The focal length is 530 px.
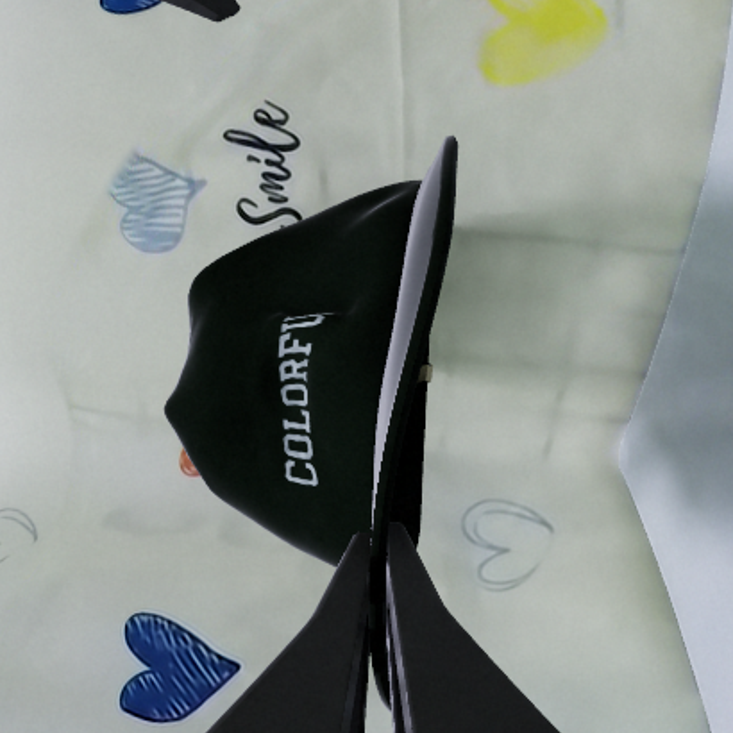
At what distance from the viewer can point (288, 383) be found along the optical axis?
8.01 inches

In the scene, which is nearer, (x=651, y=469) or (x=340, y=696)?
(x=340, y=696)

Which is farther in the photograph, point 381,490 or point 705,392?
point 705,392

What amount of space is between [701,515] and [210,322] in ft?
0.990

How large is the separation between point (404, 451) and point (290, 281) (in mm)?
145

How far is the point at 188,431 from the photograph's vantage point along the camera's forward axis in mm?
224

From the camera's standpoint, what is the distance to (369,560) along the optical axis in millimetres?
97

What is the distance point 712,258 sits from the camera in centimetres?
27.0

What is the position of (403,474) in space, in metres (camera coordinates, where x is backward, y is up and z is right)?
(-0.308, -0.064, 0.021)

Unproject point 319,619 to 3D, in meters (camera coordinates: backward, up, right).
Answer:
(-0.075, -0.038, -0.007)

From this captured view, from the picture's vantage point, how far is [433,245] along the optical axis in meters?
0.098

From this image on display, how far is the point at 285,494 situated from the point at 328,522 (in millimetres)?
21

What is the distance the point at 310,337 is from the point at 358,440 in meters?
0.041

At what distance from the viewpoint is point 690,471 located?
0.966 feet

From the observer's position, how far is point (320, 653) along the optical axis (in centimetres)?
6.6

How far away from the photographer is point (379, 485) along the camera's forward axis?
0.312 feet

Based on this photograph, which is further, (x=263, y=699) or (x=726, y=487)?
(x=726, y=487)

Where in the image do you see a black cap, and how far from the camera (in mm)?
[306, 374], 193 mm
